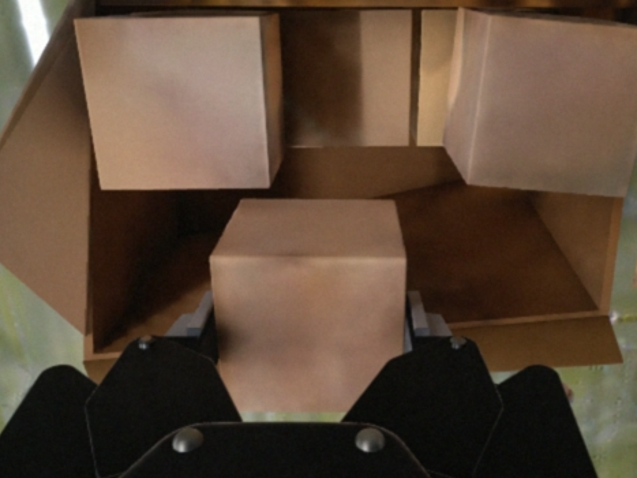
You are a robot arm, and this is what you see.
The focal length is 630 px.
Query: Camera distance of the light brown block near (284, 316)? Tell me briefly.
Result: Close to 188 millimetres.
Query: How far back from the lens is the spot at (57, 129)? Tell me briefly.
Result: 238 millimetres.
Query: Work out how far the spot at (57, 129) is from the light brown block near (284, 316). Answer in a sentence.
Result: I'd say 118 millimetres.
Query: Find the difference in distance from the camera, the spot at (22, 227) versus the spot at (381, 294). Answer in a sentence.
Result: It's 65 millimetres farther away.
